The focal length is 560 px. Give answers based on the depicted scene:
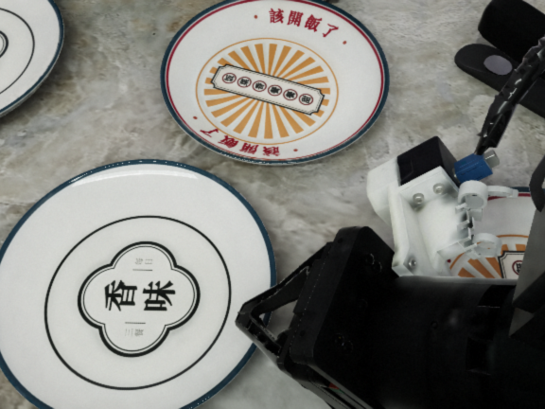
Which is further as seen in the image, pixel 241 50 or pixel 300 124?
pixel 241 50

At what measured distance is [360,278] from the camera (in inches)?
9.41

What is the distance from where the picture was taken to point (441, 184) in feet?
0.929

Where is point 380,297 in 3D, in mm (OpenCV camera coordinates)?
(46, 40, 240)

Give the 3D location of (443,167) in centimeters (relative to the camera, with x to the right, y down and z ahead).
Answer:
(8.6, -1.9, 28.6)

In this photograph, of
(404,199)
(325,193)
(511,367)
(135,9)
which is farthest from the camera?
(135,9)

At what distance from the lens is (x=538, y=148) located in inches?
16.93

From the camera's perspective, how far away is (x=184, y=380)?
0.329m

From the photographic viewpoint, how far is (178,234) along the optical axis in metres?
0.382

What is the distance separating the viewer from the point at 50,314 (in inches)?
13.84

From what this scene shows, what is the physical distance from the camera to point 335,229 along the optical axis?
15.46 inches

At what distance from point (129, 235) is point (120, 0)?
0.245 m

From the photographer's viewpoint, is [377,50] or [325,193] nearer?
[325,193]

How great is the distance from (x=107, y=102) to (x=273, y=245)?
0.599ft

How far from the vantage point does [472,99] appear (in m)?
0.454

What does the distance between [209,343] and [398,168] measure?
153 mm

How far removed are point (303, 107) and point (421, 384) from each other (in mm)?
270
